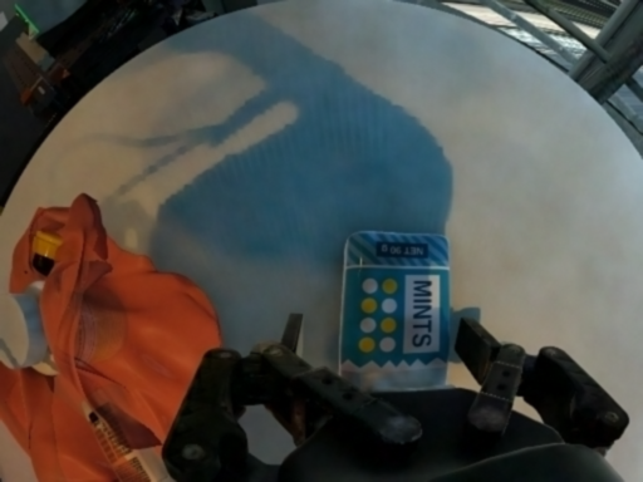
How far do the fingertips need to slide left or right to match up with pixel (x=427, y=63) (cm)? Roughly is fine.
6 centimeters to the right, approximately.
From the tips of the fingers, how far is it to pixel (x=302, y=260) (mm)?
Around 65 millimeters to pixel (x=302, y=260).
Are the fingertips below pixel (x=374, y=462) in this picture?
No.
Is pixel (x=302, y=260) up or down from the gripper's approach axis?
Go up.
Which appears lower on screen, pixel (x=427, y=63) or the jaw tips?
In the image, the jaw tips appear lower than pixel (x=427, y=63).
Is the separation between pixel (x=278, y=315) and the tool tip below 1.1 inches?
No.
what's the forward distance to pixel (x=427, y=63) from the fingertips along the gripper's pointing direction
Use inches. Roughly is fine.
4 inches from the fingertips.
